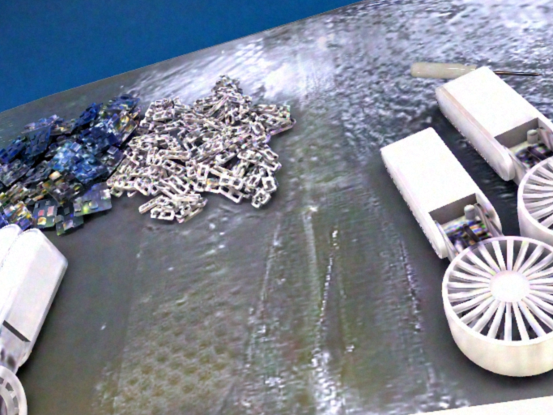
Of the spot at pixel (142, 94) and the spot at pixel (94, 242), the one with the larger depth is the spot at pixel (142, 94).
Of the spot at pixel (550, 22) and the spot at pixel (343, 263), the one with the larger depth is the spot at pixel (550, 22).
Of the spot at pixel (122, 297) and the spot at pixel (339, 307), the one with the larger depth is the spot at pixel (122, 297).
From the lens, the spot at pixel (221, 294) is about 38.5 cm away.
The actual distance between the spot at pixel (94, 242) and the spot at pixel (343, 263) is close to 21.1 cm.
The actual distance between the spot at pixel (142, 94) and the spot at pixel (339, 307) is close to 32.6 cm.
